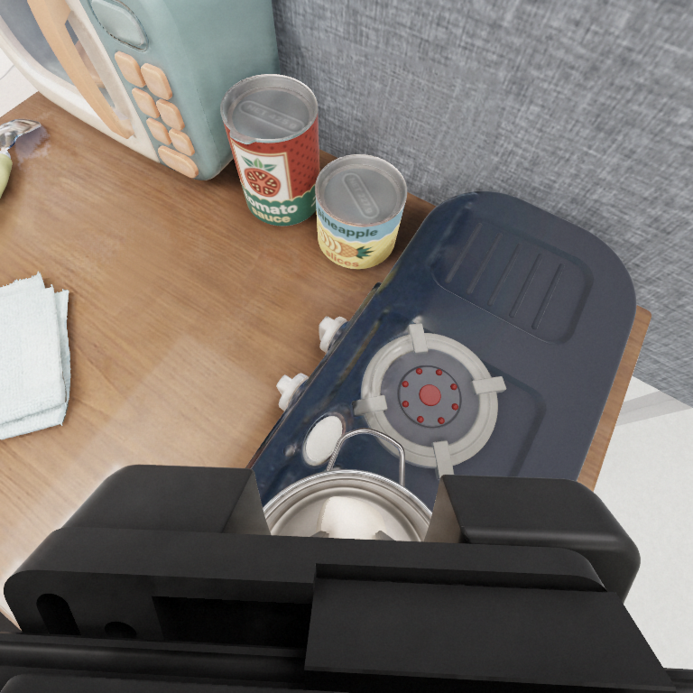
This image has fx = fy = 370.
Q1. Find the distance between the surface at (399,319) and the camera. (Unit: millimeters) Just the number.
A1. 242

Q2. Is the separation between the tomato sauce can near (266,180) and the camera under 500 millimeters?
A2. Yes.

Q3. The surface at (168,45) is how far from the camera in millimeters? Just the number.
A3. 219

